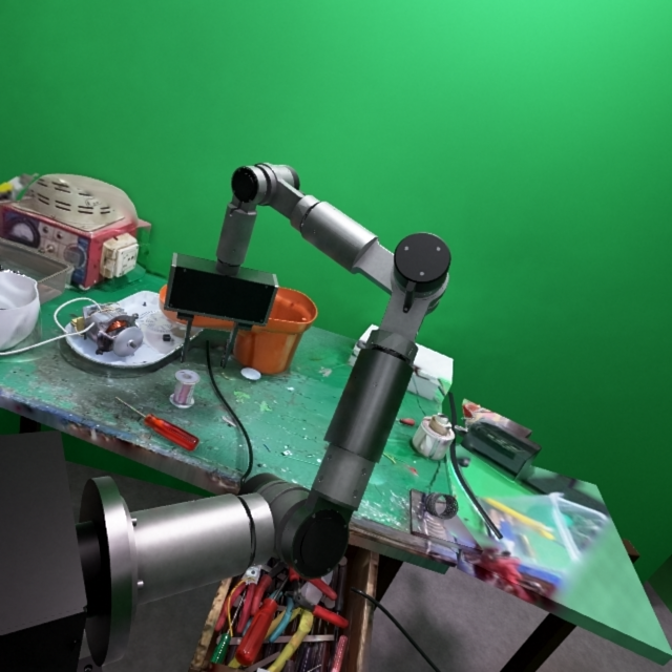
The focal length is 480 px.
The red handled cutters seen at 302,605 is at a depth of 73.1 cm.
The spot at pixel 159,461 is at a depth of 72.5 cm.
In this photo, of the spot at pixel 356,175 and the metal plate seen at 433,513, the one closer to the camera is the metal plate seen at 433,513.
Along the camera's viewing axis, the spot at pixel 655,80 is 102.4 cm out.
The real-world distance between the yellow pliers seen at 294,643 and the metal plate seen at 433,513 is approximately 27.8 cm.
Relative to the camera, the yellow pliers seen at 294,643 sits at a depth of 70.2 cm.
